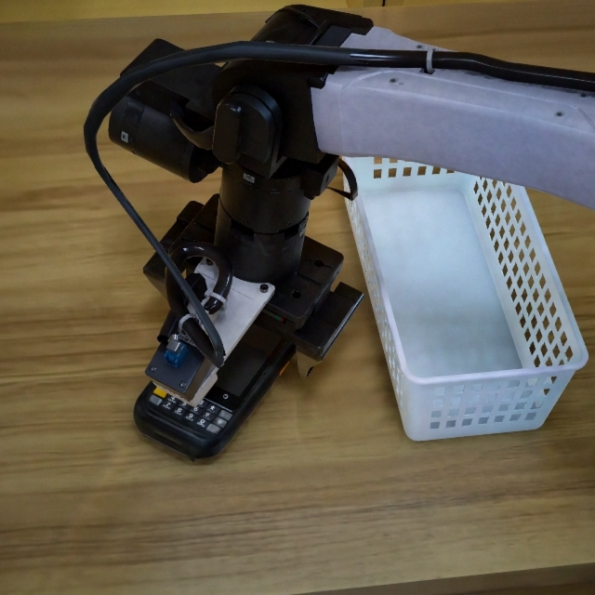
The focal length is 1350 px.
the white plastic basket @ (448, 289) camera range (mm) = 1029
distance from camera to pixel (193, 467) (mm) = 912
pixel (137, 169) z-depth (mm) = 1097
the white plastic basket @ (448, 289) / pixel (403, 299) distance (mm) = 38
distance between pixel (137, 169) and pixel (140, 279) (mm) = 119
